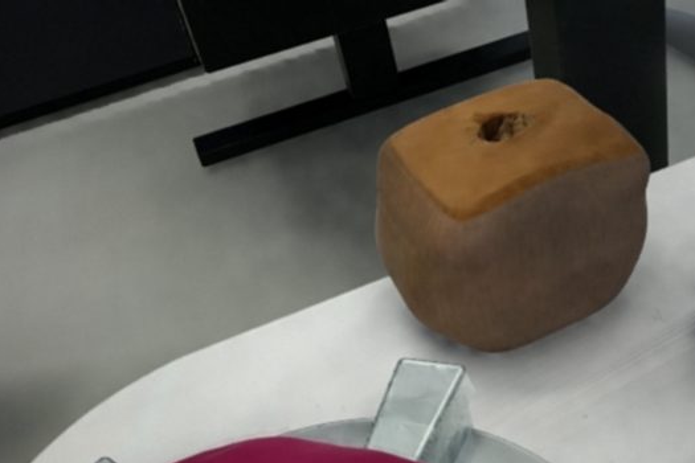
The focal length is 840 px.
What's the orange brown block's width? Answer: It measures about 7.3cm.
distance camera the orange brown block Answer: The depth is 20.1cm.
